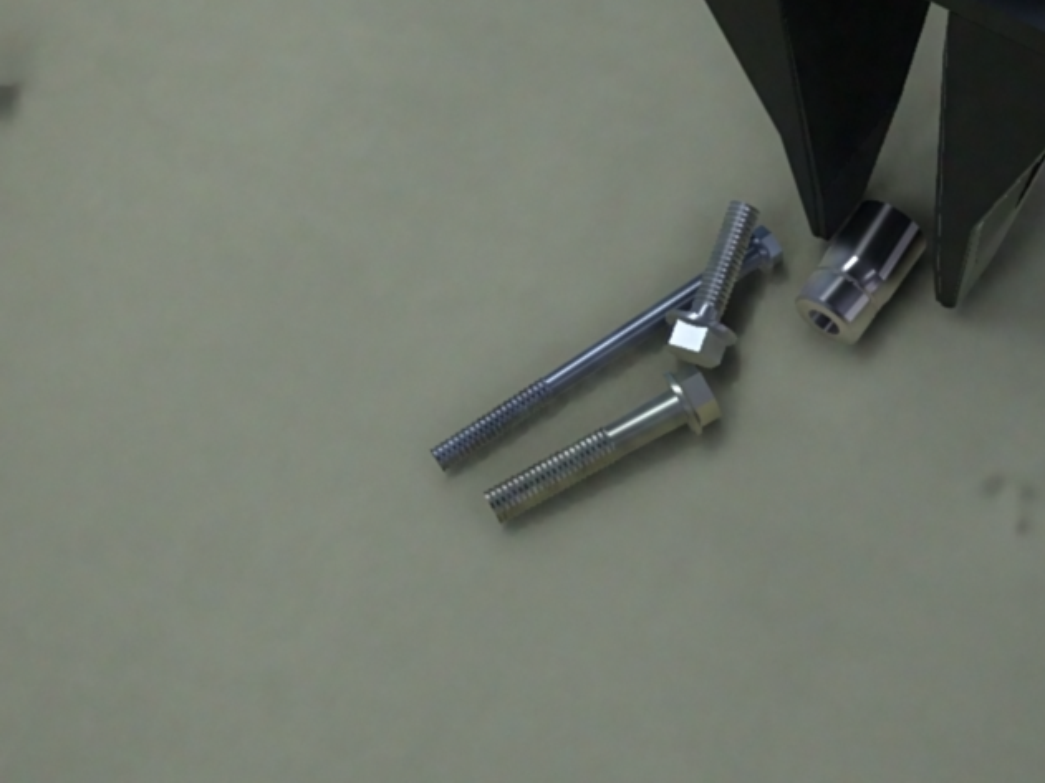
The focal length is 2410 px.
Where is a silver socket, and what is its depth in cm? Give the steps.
Location: (871, 277)
Edge pixels: (816, 332), (902, 212)
Span in pixels = sqrt((902 - 816)^2 + (332 - 212)^2) = 148 px
Physical span ≈ 2.4 cm
Depth = focal length * physical span / span in pixels = 2410 * 2.4 / 148 = 39.1 cm
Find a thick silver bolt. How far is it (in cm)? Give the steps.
Location: (580, 459)
Edge pixels: (488, 500), (710, 389)
Span in pixels = sqrt((710 - 488)^2 + (500 - 389)^2) = 248 px
Physical span ≈ 3.9 cm
Depth = focal length * physical span / span in pixels = 2410 * 3.9 / 248 = 37.9 cm
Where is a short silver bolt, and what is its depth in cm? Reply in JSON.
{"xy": [706, 345], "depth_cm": 38.3}
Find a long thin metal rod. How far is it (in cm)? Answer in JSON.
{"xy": [683, 298], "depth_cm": 39.2}
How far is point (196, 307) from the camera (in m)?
0.410
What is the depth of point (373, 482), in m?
0.386
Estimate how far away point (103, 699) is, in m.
0.371
